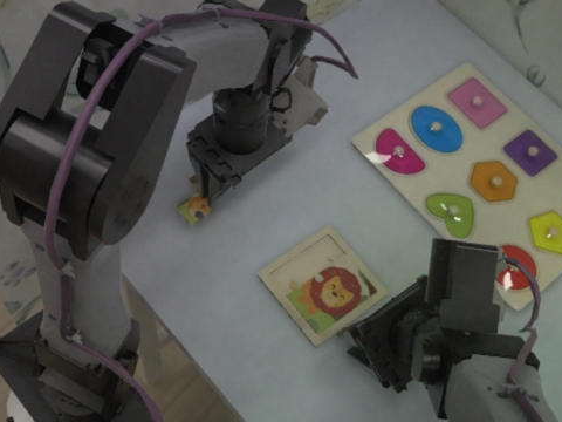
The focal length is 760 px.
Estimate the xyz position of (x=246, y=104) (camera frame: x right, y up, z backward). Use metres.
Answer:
(-0.033, 0.101, -0.725)

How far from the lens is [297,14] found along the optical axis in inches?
29.11

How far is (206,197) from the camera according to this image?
894mm

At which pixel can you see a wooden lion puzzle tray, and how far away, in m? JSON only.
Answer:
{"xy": [306, 266], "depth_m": 0.884}

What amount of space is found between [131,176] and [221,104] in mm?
254

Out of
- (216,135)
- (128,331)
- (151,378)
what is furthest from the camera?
(151,378)

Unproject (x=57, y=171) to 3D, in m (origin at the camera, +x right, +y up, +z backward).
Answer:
(-0.128, 0.023, -0.444)

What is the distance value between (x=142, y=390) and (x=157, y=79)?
0.982ft

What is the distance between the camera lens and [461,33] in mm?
1086

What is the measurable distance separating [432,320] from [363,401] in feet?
0.587

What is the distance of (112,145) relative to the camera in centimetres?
45.3

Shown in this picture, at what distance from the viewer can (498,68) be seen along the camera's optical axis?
1.060 meters

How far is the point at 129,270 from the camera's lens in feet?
2.841

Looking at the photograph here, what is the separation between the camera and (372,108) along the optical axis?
1.006 meters

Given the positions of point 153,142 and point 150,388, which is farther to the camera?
point 150,388

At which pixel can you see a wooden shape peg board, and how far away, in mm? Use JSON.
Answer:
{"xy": [493, 190], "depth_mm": 944}

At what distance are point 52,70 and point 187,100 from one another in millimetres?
112

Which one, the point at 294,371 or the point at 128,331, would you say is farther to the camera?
the point at 294,371

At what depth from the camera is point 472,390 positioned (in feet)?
1.712
